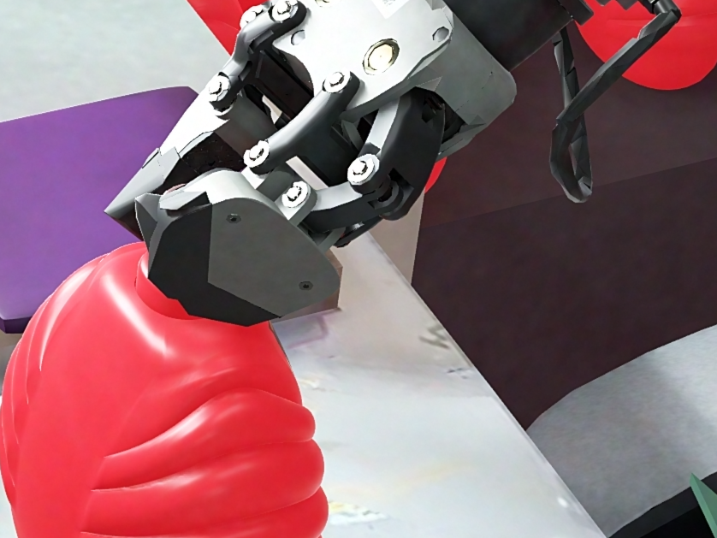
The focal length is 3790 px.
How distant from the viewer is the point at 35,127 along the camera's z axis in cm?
146.6

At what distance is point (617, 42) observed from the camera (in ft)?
7.412

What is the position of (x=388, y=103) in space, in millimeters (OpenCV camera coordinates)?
(9, -50, 1138)

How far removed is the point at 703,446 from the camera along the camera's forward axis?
2.062m

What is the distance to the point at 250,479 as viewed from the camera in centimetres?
117.6

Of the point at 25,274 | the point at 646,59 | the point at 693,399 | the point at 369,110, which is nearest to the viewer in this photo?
the point at 369,110

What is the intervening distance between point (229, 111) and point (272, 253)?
0.174ft

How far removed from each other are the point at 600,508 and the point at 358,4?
907mm

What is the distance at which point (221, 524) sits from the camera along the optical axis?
1.181 m

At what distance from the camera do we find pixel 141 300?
1187 millimetres

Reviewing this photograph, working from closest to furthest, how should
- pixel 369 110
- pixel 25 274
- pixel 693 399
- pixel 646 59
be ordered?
1. pixel 369 110
2. pixel 25 274
3. pixel 693 399
4. pixel 646 59

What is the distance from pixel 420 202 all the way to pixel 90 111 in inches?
14.65

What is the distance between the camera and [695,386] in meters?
2.114

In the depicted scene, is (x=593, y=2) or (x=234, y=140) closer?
(x=234, y=140)

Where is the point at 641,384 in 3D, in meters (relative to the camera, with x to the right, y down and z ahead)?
(0.158, 0.065, 2.124)

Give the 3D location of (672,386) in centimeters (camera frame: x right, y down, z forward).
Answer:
(17.5, 6.5, 211.7)

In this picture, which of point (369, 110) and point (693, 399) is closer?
point (369, 110)

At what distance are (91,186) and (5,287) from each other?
0.064 m

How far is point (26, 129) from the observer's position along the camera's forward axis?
4.805 feet

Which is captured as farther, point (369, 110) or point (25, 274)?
point (25, 274)

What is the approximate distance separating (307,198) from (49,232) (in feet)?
0.981

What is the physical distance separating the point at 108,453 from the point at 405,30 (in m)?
0.165

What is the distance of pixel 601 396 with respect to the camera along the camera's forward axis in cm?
212.1
